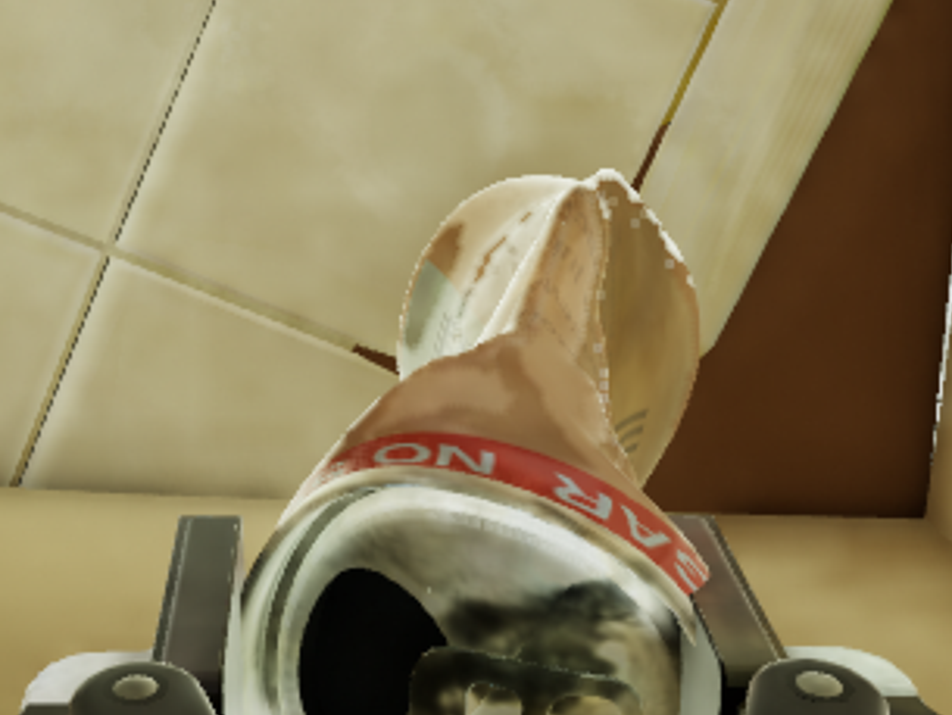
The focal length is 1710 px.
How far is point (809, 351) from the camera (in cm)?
42.6
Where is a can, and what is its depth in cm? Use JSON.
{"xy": [401, 585], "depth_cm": 18.2}
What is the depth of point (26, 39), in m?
0.402
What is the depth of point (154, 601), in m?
0.365
